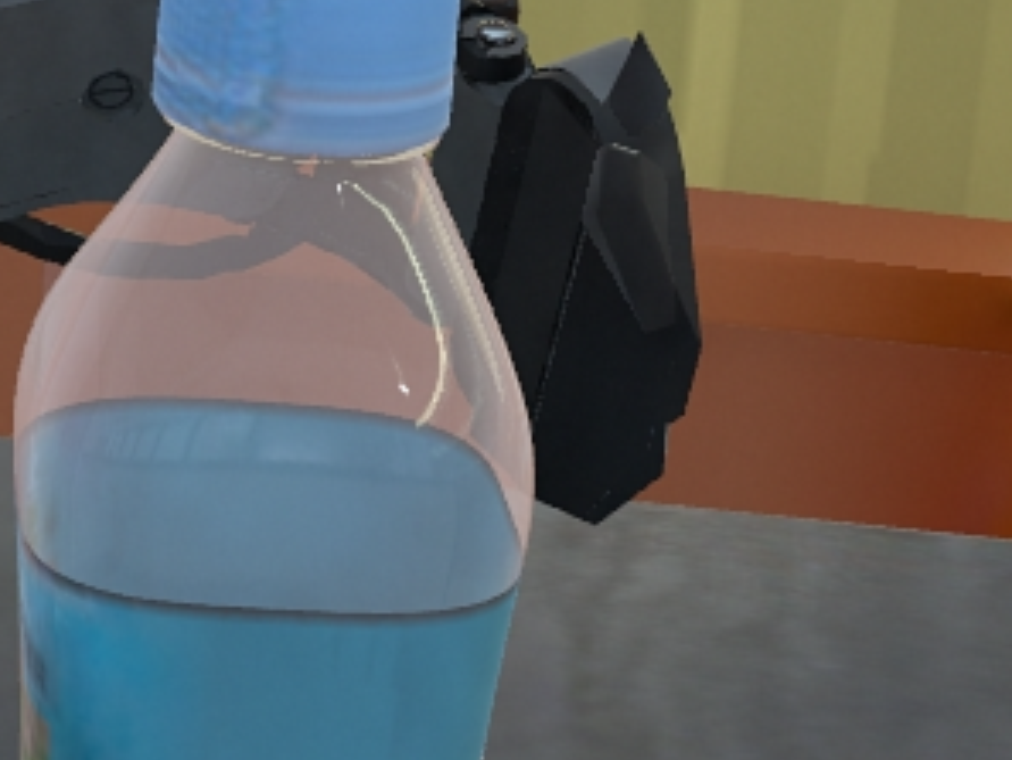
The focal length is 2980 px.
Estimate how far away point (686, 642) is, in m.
0.553
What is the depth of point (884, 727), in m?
0.529
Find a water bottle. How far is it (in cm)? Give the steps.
Pixel: (236, 366)
Edges: (17, 583), (514, 602)
Size in pixels = sqrt((514 - 17)^2 + (602 - 583)^2) = 497 px
Real size: about 5.3 cm
Distance from the camera = focal length * real size / size in pixels = 2980 * 5.3 / 497 = 31.8 cm
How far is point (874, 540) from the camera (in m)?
0.607
